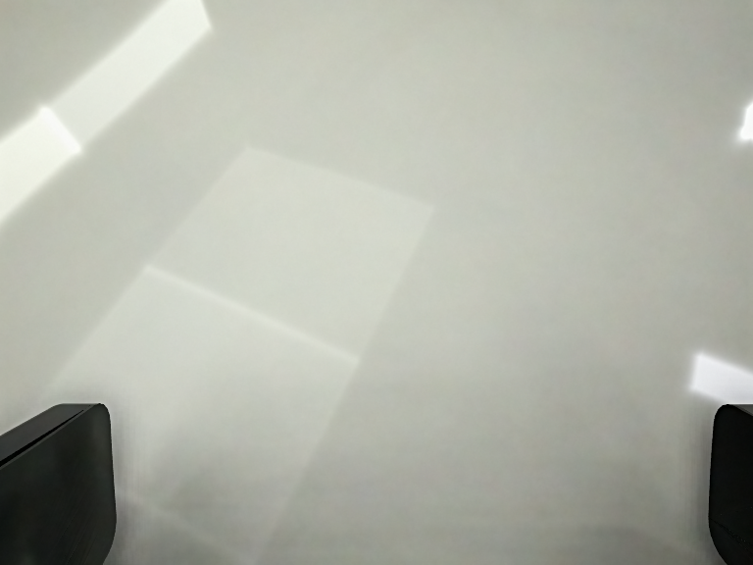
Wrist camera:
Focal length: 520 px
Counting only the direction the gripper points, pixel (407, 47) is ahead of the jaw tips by 5.5 cm.
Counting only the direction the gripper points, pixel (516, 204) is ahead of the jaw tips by 2.6 cm.
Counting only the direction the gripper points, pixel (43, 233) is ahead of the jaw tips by 2.4 cm.
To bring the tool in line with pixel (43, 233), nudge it left.
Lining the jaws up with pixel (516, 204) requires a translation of 2.4 cm right and 3.9 cm up.
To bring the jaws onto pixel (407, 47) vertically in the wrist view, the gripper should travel 8.0 cm up.
